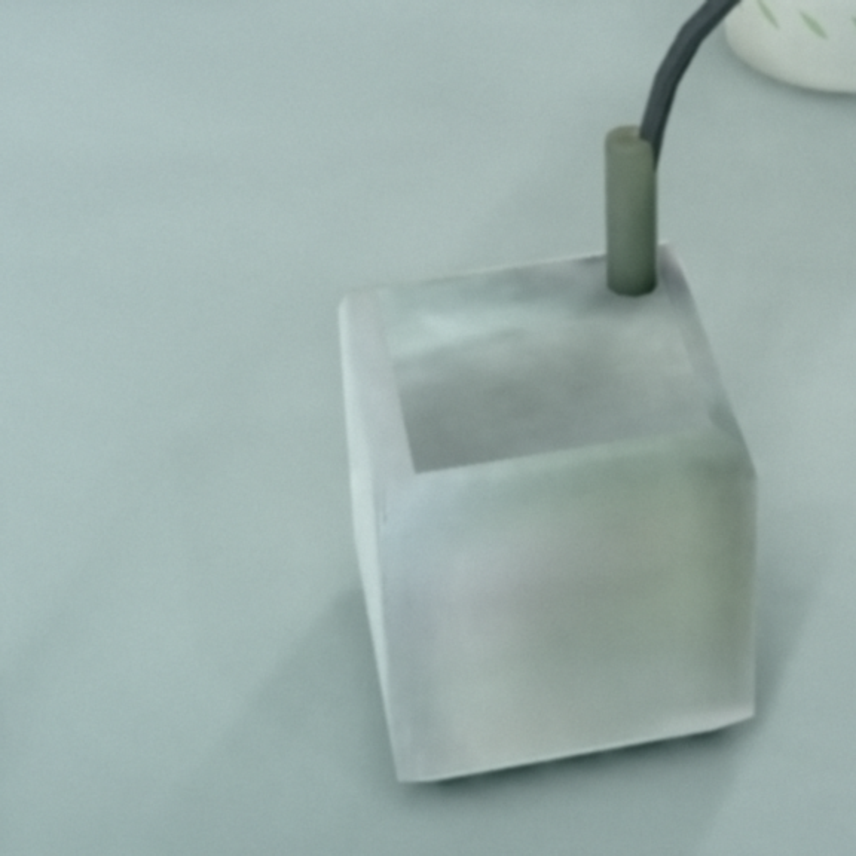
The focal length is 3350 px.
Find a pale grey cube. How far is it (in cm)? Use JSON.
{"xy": [602, 407], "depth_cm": 52.0}
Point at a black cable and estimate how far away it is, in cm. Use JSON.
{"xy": [700, 28], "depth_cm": 52.1}
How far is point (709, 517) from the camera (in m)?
0.52
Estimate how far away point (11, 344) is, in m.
0.65
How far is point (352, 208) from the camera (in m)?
0.69
